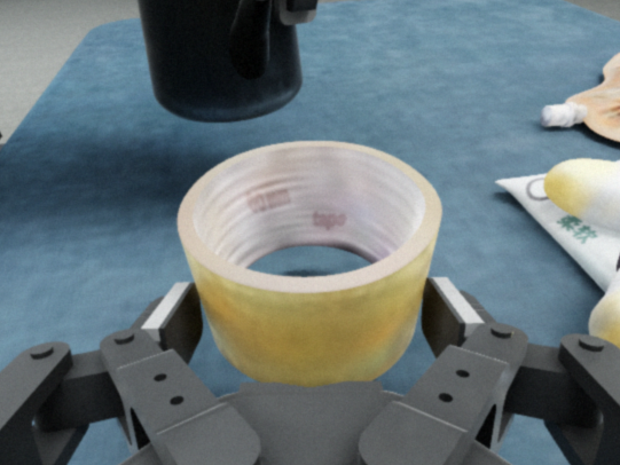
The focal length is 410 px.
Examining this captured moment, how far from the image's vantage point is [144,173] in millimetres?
309

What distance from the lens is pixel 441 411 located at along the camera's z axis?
2.68 inches

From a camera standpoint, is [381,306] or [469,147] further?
[469,147]

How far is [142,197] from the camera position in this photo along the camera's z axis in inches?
11.23

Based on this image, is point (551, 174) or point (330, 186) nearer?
point (330, 186)

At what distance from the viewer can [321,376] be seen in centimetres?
14.0

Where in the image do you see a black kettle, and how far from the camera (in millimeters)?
[213, 79], 213 millimeters

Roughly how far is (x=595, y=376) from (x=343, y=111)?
330 millimetres

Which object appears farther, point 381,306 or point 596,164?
point 596,164

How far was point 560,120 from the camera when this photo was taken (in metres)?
0.340

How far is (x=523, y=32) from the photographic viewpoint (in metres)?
0.544

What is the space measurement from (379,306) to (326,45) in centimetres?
48.1

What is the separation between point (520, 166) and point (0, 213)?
367 mm

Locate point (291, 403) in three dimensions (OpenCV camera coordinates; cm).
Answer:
(-0.4, 3.5, 7.9)

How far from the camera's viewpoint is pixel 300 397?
3.19 inches

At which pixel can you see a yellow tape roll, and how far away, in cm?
(304, 187), 18.5 cm

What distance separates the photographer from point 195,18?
0.651 ft

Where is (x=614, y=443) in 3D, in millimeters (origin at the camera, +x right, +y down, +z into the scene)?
(58, 41, 77)

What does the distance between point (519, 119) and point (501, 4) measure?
0.399 meters
